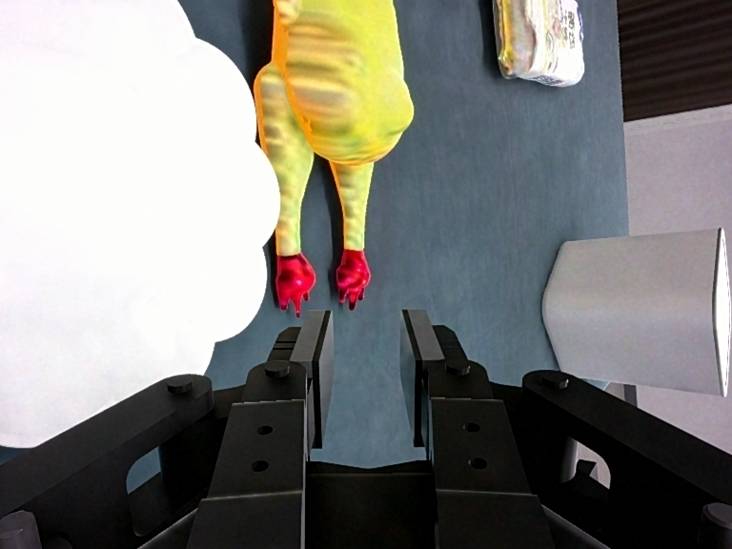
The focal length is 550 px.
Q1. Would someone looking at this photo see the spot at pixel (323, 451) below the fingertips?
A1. Yes.

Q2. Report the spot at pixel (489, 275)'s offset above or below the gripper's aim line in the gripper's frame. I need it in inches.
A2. It's 2.9 in down in the gripper's frame.

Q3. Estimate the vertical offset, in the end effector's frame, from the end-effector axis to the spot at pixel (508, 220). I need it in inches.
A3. The gripper should go 1.3 in down.

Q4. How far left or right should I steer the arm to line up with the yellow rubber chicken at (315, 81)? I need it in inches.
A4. 0.9 in left, roughly.

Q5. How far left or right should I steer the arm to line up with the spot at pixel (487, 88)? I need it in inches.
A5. 4.4 in right, roughly.

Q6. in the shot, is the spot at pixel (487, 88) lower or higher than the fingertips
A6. The spot at pixel (487, 88) is higher in the shot.

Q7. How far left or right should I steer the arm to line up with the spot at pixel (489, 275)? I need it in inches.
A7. 4.4 in right, roughly.

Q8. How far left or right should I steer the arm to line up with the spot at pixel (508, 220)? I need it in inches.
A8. 5.5 in right, roughly.

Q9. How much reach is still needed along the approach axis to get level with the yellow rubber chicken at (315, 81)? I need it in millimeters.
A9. I'd say 118 mm.

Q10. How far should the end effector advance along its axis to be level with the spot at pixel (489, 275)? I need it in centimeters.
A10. 33.0 cm ahead.

